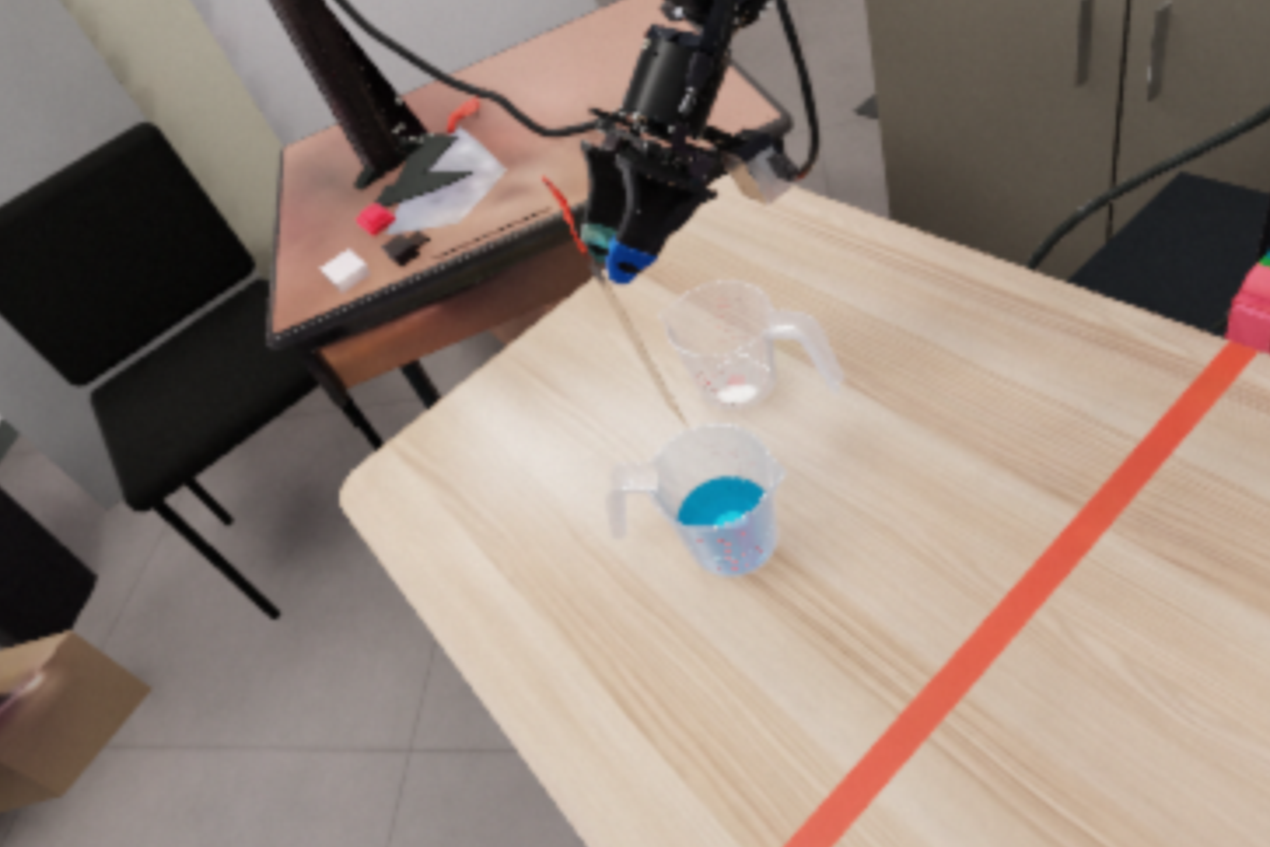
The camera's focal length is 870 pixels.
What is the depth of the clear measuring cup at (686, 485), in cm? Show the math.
Physical span: about 12.1 cm
Edge pixels: (622, 462), (776, 519)
Span in pixels = sqrt((776 - 622)^2 + (519 - 462)^2) = 164 px
Depth = focal length * physical span / span in pixels = 870 * 12.1 / 164 = 64.2 cm
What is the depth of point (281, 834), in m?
1.429
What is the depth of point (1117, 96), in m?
1.289
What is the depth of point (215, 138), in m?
2.036
